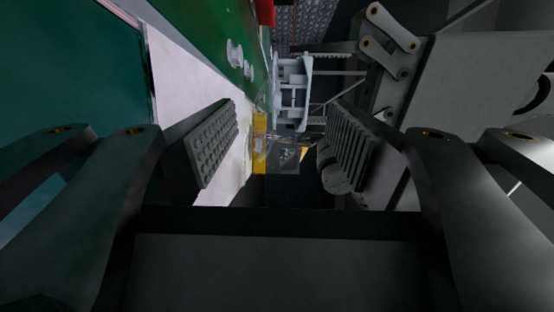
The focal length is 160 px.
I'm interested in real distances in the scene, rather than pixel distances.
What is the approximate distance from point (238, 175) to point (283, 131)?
1.233ft

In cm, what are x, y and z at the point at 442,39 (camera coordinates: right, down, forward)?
(12.9, -9.0, 12.7)

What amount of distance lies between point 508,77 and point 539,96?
4.9 centimetres

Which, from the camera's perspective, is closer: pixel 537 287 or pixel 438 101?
pixel 537 287

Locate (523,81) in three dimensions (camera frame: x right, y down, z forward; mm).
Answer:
(206, -63, 137)

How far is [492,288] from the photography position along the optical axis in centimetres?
1.4

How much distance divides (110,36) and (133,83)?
4.4 cm

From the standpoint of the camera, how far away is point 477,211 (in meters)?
0.020

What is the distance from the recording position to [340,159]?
0.076 meters

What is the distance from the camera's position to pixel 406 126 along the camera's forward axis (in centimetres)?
16.2

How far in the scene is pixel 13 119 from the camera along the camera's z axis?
0.106 meters

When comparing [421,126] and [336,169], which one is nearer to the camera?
[421,126]

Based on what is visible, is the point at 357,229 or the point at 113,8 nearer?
the point at 357,229

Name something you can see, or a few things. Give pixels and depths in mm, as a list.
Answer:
- red plastic bin [264,16]: 896 mm
- white plastic housing [295,113]: 143 mm

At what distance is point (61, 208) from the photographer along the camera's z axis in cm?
2.1

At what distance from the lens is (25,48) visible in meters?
0.111

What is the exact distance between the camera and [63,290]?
0.044 feet

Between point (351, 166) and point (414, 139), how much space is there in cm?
2.9
